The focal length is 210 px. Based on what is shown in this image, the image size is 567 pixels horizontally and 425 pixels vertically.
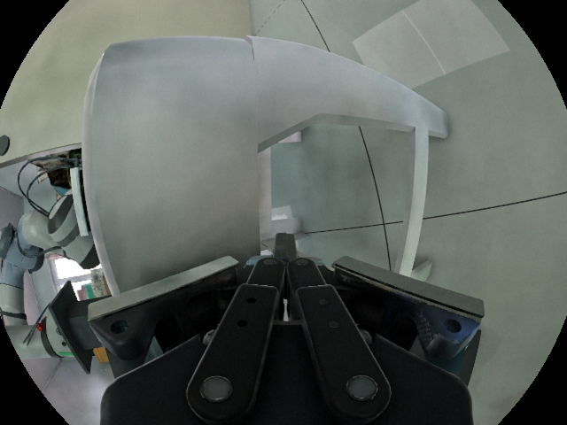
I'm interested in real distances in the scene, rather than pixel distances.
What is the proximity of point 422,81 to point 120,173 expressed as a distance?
43.1 cm

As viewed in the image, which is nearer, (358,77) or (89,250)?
(358,77)

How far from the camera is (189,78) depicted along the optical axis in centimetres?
7.2

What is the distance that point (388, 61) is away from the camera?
29.9 centimetres

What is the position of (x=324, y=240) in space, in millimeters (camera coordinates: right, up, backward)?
(107, -73, -532)

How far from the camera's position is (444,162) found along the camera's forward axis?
0.888ft

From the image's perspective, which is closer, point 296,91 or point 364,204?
point 296,91

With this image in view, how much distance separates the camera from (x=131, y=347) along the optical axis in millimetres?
35

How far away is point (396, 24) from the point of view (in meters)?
0.251

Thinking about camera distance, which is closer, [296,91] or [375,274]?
[375,274]

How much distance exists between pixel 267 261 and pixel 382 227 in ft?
1.235

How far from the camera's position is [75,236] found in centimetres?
28.9

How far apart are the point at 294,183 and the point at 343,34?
1.417 feet

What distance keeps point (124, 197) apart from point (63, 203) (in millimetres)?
453

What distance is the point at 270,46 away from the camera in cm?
8.9

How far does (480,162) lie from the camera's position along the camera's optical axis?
217 millimetres

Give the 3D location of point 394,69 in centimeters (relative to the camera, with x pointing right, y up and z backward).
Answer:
(21.6, 27.8, -29.6)
